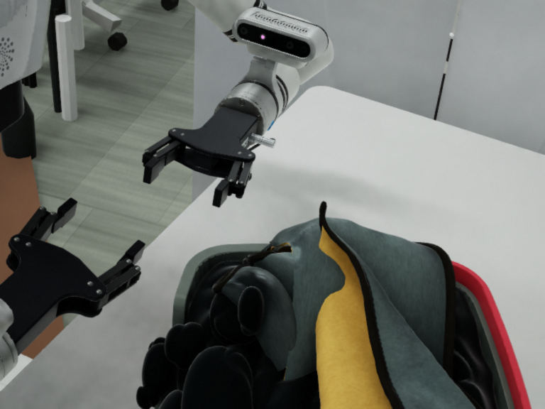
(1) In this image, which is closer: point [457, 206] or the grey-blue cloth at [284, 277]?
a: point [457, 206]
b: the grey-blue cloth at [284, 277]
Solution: b
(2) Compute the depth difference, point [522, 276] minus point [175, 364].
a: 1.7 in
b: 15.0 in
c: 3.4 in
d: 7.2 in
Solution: b
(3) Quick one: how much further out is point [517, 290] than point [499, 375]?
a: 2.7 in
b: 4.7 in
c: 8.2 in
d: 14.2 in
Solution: d
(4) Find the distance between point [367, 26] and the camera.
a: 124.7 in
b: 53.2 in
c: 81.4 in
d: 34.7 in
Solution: b
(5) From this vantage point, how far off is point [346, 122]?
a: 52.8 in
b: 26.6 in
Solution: a
